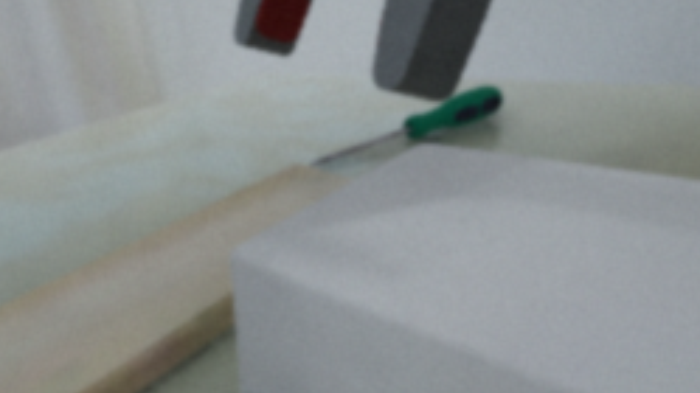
<question>camera to the spot at [459, 371] distance pls
In mm, please.</question>
<answer>~80 millimetres</answer>
<question>In this picture, how far from the camera is the spot at [490, 200]? In mm, please.</question>
<answer>~126 millimetres</answer>
<question>Which object lies further away from the lens, the spot at [645, 287] or the green screwdriver near [451, 116]?</question>
<answer>the green screwdriver near [451, 116]</answer>
<question>Depth reading at the spot at [338, 228]? In mm, please.</question>
<answer>~115 millimetres</answer>
<question>quick q: the spot at [136, 172] under 300 millimetres from the cam? Answer yes or no.</question>
<answer>no</answer>
